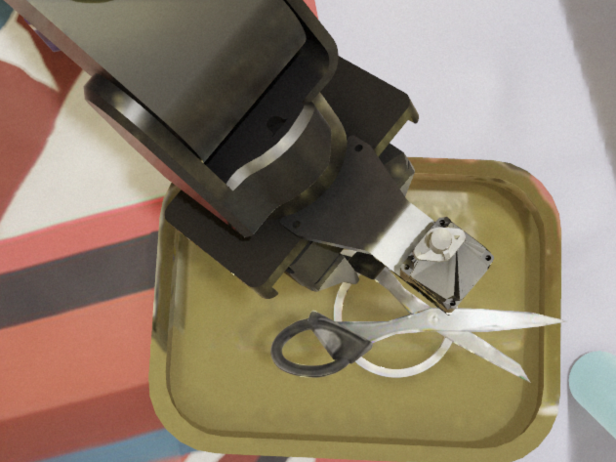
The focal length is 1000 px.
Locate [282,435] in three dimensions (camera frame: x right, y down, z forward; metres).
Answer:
(-0.017, 0.133, 0.648)

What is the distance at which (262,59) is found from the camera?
33.7cm

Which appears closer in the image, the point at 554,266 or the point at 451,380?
the point at 554,266

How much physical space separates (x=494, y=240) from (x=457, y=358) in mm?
83

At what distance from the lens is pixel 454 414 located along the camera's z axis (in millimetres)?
646

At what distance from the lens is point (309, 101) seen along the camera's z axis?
1.200 feet

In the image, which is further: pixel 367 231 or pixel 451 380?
pixel 451 380

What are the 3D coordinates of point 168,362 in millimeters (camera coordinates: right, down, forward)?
(-90, 85, 645)

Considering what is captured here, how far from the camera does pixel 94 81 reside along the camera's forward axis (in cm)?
33.7

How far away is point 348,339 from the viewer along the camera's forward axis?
48.9cm

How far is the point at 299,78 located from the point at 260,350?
1.052 ft

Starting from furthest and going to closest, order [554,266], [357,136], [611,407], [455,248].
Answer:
1. [554,266]
2. [611,407]
3. [357,136]
4. [455,248]

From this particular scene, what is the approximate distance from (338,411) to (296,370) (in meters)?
0.168

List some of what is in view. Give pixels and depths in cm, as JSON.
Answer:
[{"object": "black handled scissors", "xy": [454, 328], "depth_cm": 48.7}, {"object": "white tape roll", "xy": [397, 374], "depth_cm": 64.2}]

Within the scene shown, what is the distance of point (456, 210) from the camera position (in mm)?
666

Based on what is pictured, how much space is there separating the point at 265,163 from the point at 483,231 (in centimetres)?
33.2

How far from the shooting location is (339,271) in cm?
43.5

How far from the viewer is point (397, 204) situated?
38.4 cm
